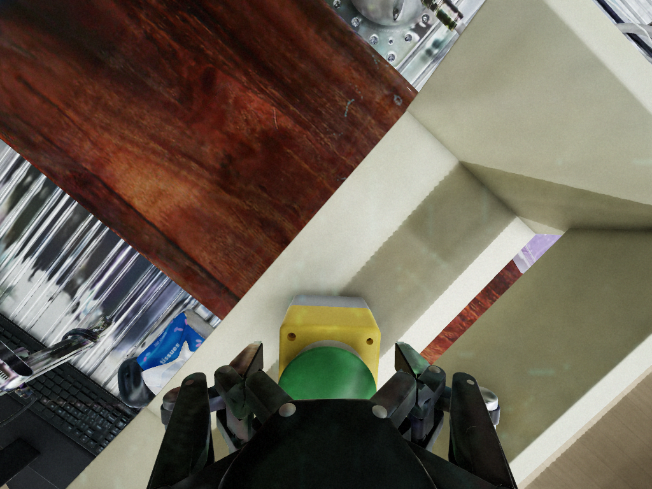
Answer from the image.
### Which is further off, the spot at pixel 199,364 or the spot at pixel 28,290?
the spot at pixel 28,290

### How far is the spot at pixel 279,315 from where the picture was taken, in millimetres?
225 mm

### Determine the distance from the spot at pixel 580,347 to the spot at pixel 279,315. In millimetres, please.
205 mm

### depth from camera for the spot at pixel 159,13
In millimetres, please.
444 mm

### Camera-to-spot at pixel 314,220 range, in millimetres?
216 mm

